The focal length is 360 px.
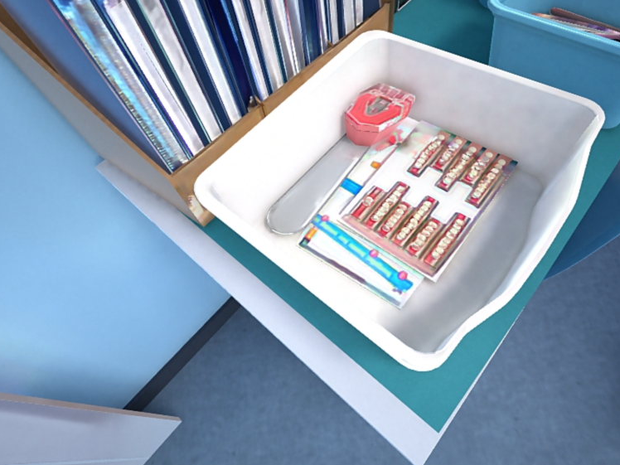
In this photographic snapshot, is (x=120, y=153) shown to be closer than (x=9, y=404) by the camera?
Yes

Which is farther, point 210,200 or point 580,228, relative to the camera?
point 580,228

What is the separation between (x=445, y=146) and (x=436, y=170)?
43 millimetres

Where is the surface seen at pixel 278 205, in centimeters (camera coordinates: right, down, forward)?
(-4.1, -3.4, 46.2)

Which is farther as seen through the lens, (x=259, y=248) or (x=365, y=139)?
(x=365, y=139)

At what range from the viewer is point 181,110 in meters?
0.363

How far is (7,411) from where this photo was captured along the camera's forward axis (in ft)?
1.850

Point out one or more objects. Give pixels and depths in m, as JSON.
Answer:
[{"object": "white bin", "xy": [549, 195], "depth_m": 0.381}, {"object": "dental tooth sample card", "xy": [449, 197], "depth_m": 0.435}, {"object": "folder", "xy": [162, 94], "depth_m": 0.337}, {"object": "gray case", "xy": [306, 196], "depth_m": 0.463}, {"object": "blue strip card", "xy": [338, 241], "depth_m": 0.431}, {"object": "red dental model", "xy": [385, 100], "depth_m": 0.481}]

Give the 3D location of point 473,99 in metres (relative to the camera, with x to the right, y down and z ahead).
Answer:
(0.198, -0.161, 0.432)

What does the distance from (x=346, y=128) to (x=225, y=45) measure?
19.6 cm

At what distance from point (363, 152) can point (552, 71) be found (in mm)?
255

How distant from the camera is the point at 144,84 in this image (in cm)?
31.8

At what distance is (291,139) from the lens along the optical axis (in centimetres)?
43.7

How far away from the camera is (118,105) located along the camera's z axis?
32.2cm

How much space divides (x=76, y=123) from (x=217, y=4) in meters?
0.285

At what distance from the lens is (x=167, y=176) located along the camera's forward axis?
39.0cm

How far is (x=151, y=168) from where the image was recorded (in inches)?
15.75

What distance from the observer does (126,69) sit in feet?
0.977
